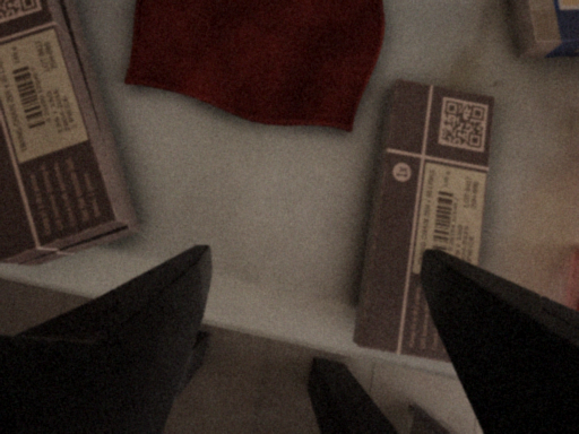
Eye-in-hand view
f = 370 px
Question: Which one's further back, point (61, 225) or the brown box @ (77, 43)?
(A) point (61, 225) (B) the brown box @ (77, 43)
Answer: (B) the brown box @ (77, 43)

Question: How far into the scene is point (342, 80), counting from the camera?
(A) 9.8 centimetres (B) 64.0 centimetres (C) 34.3 centimetres (D) 18.4 centimetres
Answer: (D) 18.4 centimetres

Question: If you stretched a string from the brown box @ (77, 43) straight to point (342, 80), how long would it be?
(A) 4.1 centimetres (B) 12.6 centimetres (C) 7.2 centimetres (D) 2.4 centimetres
Answer: (B) 12.6 centimetres

Question: Who's closer to the camera, point (230, 89) or point (66, 66)?
(A) point (66, 66) (B) point (230, 89)
Answer: (A) point (66, 66)

Question: What's the depth to point (245, 118)?
(A) 35.4 centimetres (B) 18.1 centimetres
Answer: (B) 18.1 centimetres

Question: From point (66, 66), how far is point (305, 25)?
(A) 11.4 centimetres (B) 19.4 centimetres
Answer: (A) 11.4 centimetres

Question: i need the depth for point (305, 25)
(A) 31.2 centimetres (B) 51.5 centimetres (C) 18.9 centimetres (D) 85.0 centimetres
Answer: (C) 18.9 centimetres

